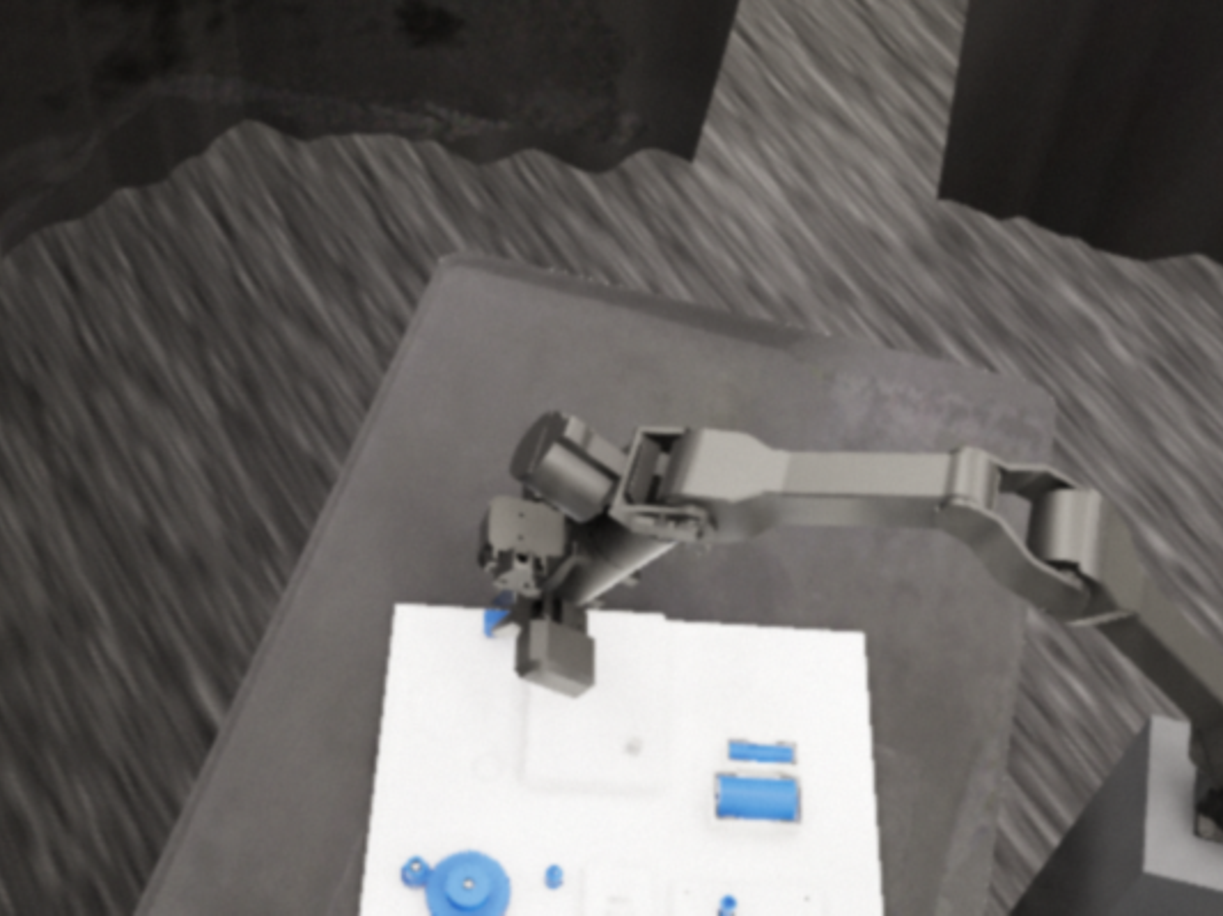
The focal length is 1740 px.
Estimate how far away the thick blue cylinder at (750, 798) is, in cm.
132.7
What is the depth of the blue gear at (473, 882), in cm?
125.2
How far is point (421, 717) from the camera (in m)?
1.353
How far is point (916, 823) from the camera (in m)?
1.348
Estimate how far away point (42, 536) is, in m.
2.280
